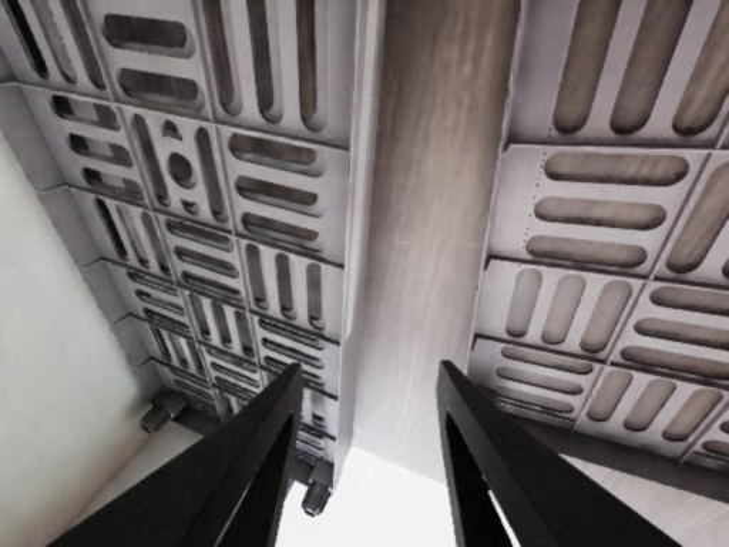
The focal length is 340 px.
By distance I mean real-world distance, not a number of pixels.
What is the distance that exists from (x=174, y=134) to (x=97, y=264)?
5.70 inches

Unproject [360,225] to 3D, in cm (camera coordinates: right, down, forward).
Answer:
(-0.2, -2.1, 14.9)

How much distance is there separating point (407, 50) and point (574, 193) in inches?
3.69

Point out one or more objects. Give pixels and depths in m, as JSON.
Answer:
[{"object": "gray perforated shelf panel", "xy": [523, 144], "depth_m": 0.141}]

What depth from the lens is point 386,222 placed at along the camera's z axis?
0.636 feet

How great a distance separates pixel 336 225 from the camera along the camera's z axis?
0.512ft

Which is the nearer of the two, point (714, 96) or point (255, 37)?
point (714, 96)

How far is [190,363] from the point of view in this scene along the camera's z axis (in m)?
0.30

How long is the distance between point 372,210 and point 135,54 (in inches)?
4.98

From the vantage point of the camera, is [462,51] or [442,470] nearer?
[462,51]

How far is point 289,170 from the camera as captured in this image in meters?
0.15

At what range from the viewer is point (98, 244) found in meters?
0.24

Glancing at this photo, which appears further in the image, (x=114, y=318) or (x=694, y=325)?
(x=114, y=318)

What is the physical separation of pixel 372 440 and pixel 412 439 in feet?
0.16

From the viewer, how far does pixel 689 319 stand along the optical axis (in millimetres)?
159

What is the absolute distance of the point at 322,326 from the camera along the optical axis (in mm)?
207

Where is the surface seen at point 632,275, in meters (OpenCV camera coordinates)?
(0.123, 0.001, 0.156)

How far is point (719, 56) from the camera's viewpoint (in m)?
0.11
